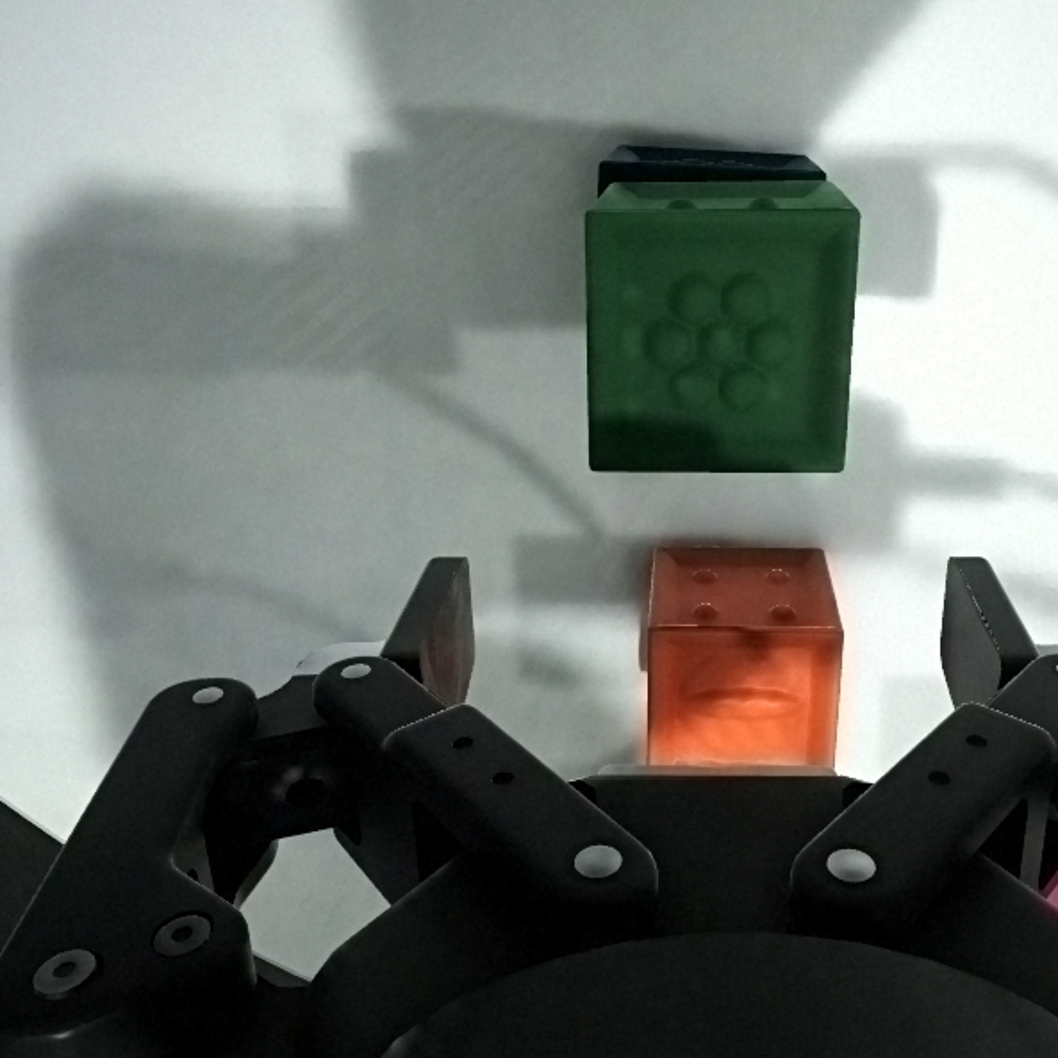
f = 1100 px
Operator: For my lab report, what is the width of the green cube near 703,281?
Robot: 5.3 centimetres
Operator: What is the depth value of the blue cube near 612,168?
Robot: 26.0 centimetres
